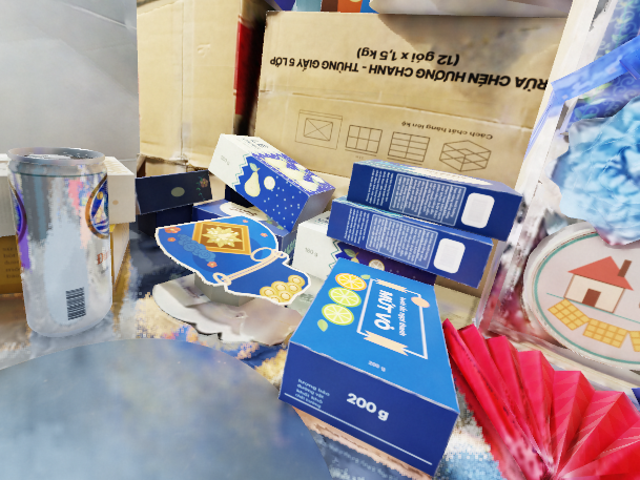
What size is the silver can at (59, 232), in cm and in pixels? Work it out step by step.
Actual size ≈ 14.0 cm
Opposite edges: (56, 147), (63, 335)
Size in pixels = √((63 - 56)² + (335 - 147)²) = 188 px
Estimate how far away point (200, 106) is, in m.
0.472
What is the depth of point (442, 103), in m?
0.352
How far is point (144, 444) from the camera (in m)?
0.146
